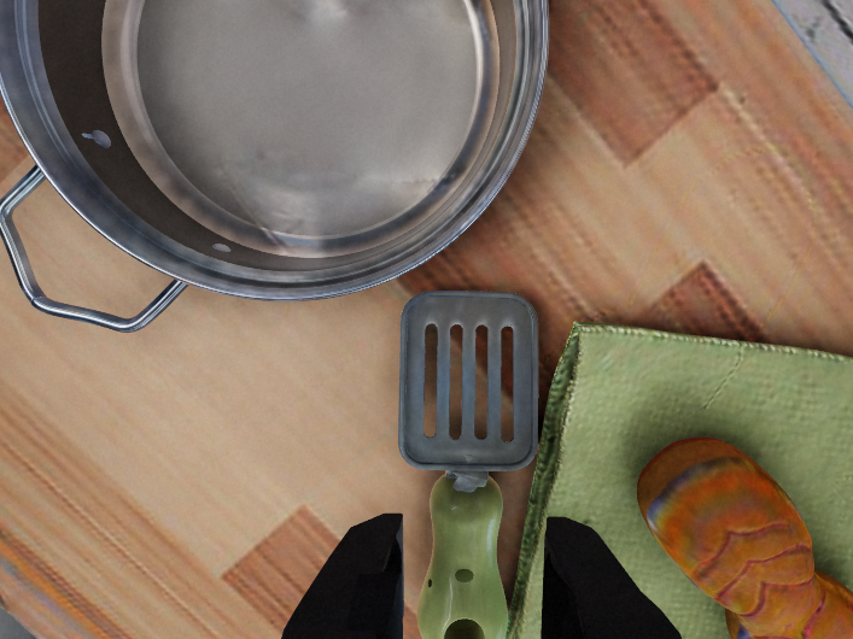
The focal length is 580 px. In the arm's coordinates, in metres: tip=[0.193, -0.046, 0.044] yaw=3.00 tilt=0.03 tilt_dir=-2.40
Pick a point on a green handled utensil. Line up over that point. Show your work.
Green handled utensil: at (467, 582)
Spot straight below the gripper: (467, 543)
Gap right in the image: about 0.000 m
Gap up in the image: about -0.010 m
Image right, in the arm's axes = (cos(yaw), sin(yaw)) = (cos(3.00), sin(3.00)) = (-0.990, 0.141)
Image up, in the arm's axes = (-sin(yaw), cos(yaw)) = (-0.141, -0.990)
Move = gap right * image right + gap up * image up = 0.000 * (-0.990, 0.141) + (-0.010) * (-0.141, -0.990) = (0.001, 0.010) m
Target = tip + move = (0.193, -0.046) + (0.001, 0.010) = (0.194, -0.036) m
Length of the move = sqrt(0.001^2 + 0.010^2) = 0.010 m
Lined up before moving (within 0.02 m)? 0.010 < 0.02, so yes
